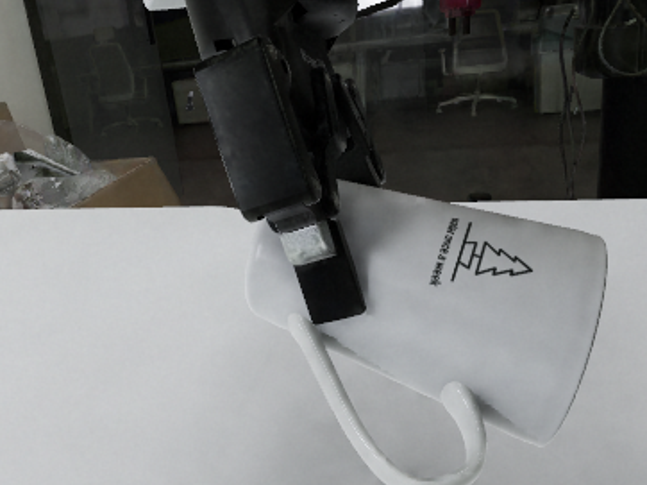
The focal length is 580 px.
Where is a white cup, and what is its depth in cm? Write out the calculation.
Location: (442, 333)
Opposite edges: (255, 313), (580, 382)
Size in the image = √((580 − 255)² + (382 − 313)²) = 332 px
Actual size ≈ 12.4 cm
Depth = focal length × actual size / size in the image = 580 × 12.4 / 332 = 21.7 cm
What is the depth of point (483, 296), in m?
0.201
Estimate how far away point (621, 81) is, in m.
1.346
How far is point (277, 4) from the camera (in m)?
0.223
